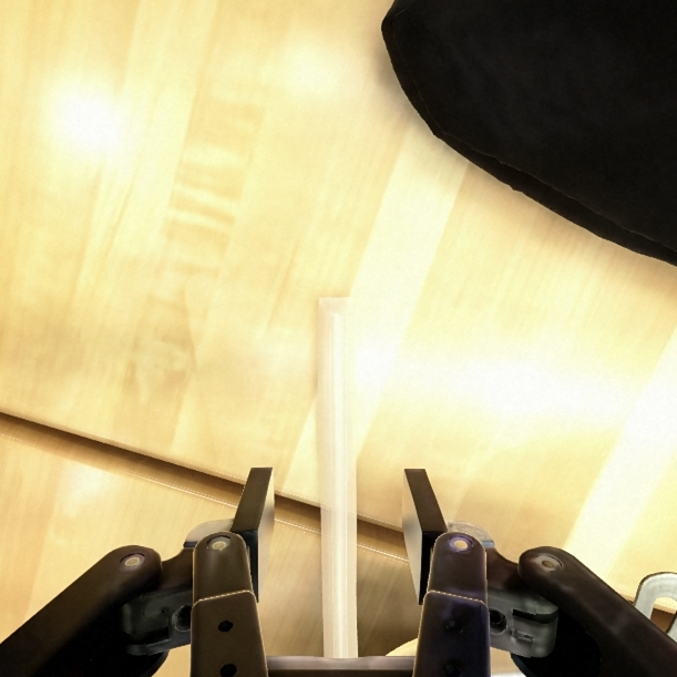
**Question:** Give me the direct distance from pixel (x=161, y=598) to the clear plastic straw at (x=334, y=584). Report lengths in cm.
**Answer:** 12.9 centimeters

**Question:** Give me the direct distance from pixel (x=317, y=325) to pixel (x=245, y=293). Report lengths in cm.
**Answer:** 3.2 centimeters

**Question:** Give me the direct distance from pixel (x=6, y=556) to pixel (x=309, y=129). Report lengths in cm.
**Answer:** 23.3 centimeters

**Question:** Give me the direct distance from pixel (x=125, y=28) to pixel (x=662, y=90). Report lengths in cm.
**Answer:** 17.2 centimeters

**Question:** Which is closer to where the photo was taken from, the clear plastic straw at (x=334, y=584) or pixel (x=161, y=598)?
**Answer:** pixel (x=161, y=598)

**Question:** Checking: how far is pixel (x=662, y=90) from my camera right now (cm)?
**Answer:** 11.8 centimeters

